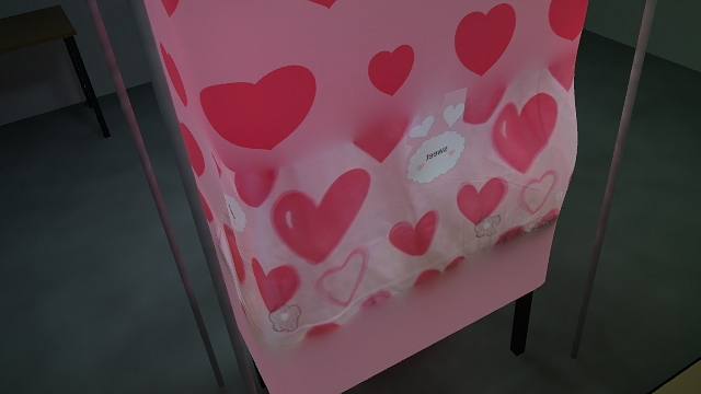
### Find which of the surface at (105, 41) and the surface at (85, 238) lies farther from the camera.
surface at (85, 238)

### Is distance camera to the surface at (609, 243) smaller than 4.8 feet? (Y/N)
N

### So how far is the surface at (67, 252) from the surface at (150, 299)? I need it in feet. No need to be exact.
2

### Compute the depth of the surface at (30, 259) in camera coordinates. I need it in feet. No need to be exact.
10

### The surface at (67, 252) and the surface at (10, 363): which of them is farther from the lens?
surface at (67, 252)

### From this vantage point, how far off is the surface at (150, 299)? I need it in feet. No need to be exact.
9

